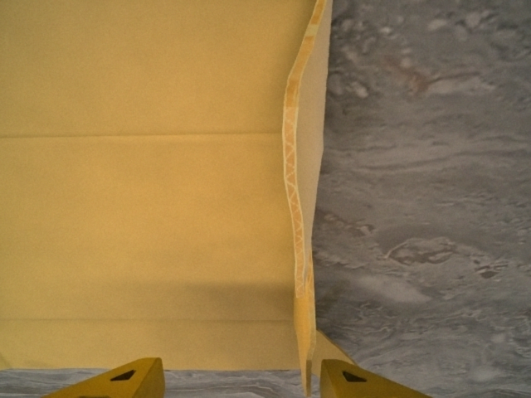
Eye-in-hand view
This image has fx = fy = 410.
Before grasping the spot at x=482, y=370, what lateral and vertical alignment move is needed, in centimeters?
Answer: 12 cm to the right, 8 cm down
gripper axis vs the spot at x=276, y=388: inside 5 cm?
Answer: no
In which direction and by how much should the end effector translate sideways to align with the spot at x=22, y=60, in centimeters?
Answer: 4 cm to the left
Along the approach direction, how far is the spot at x=482, y=370 past the fingertips, in centimeters?
Answer: 7 cm
